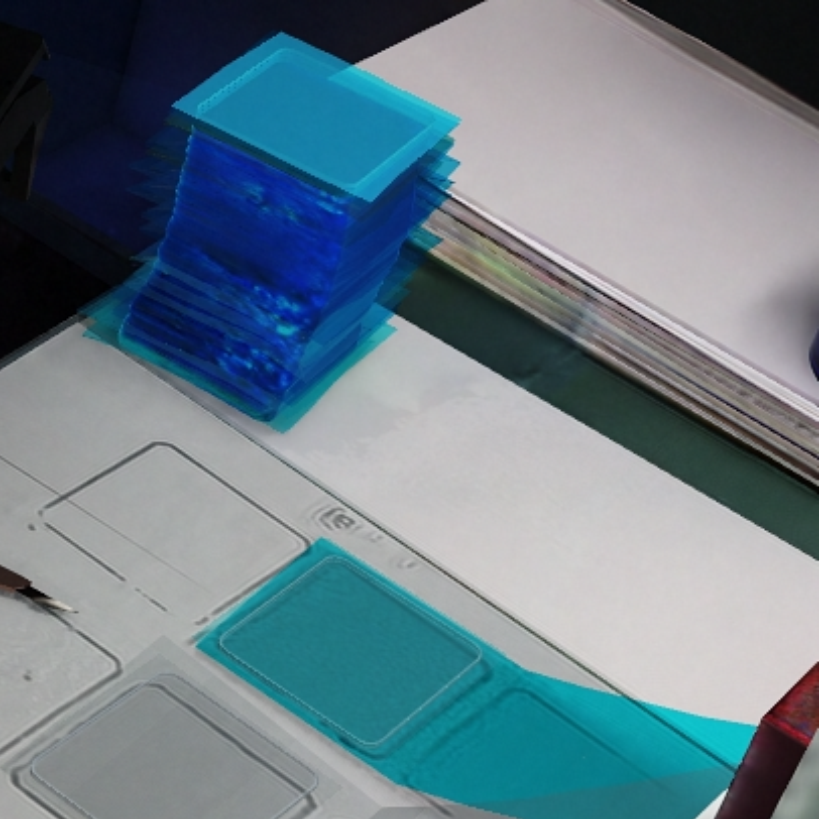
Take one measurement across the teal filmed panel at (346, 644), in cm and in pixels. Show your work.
Real span ≈ 12.2 cm
Edge pixels: (260, 587), (443, 709)
Span in pixels = sqrt((443 - 260)^2 + (709 - 587)^2) = 220 px
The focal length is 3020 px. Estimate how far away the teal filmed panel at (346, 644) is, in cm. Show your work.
Depth = focal length * real span / span in pixels = 3020 * 12.2 / 220 = 167.5 cm
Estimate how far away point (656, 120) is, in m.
2.070
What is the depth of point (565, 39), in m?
2.132
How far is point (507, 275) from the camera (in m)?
1.928
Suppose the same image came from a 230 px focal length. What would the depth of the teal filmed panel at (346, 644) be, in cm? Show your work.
Depth = focal length * real span / span in pixels = 230 * 12.2 / 220 = 12.8 cm
